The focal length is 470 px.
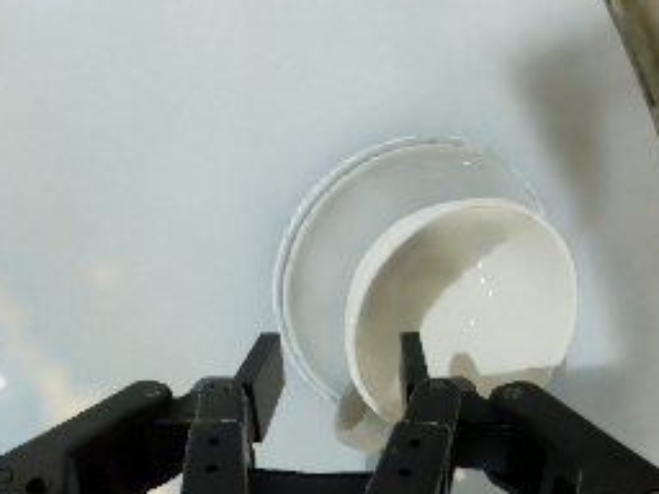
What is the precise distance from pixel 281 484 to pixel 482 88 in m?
0.230

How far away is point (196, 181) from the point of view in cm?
23.1

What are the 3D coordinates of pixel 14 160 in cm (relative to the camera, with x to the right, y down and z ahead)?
(-17.2, -4.0, 21.2)

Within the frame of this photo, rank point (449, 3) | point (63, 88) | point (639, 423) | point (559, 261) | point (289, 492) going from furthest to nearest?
point (639, 423), point (449, 3), point (63, 88), point (559, 261), point (289, 492)

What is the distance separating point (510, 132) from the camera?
0.825ft

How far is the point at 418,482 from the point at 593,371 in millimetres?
296

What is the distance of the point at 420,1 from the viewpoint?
22.7 cm

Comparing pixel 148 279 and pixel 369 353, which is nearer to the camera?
pixel 369 353

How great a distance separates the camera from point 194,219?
0.235 metres

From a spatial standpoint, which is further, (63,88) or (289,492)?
(63,88)

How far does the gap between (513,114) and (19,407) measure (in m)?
0.354

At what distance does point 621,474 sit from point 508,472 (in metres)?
0.039

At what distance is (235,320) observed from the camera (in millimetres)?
250

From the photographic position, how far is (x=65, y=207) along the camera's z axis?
0.222 meters

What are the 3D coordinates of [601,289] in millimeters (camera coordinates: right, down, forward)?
(187, 35, 287)

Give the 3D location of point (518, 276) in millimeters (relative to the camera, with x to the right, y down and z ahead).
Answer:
(93, 17, 219)

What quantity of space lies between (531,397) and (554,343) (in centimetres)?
11.2

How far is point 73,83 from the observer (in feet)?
0.685

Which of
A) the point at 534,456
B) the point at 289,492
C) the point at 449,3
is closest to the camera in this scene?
the point at 289,492

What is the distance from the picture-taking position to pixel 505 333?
225mm

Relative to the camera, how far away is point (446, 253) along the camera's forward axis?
23.3 cm

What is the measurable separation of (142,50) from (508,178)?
0.654 feet

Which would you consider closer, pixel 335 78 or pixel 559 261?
pixel 559 261
